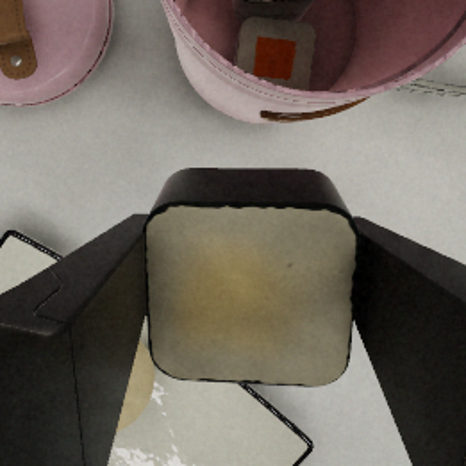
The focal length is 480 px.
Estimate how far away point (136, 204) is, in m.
0.294
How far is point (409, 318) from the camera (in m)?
0.077
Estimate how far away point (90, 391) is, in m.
0.067
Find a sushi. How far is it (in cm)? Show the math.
Position in the image: (218, 282)
Opposite edges: (251, 168), (251, 383)
Size in the image = 383 − 168 = 215 px
True size ≈ 4.5 cm
Distance from the camera = focal length × true size / size in the image = 480 × 4.5 / 215 = 10.0 cm
